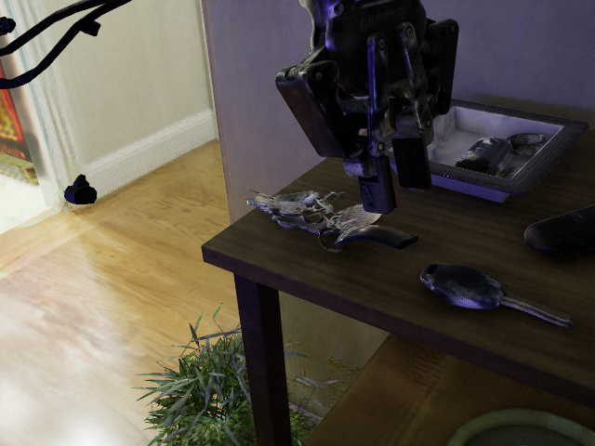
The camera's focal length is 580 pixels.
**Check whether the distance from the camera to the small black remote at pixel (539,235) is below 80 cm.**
Yes.

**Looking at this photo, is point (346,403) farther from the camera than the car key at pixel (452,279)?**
Yes.

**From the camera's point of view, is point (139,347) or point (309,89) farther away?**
Point (139,347).

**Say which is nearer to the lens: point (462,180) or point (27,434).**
Point (462,180).

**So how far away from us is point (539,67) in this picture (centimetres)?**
~58.1 cm.

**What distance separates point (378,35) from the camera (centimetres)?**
~32.1 cm.

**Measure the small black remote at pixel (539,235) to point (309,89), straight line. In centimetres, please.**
~19.9 cm.

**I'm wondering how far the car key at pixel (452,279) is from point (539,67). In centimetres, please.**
~32.8 cm.

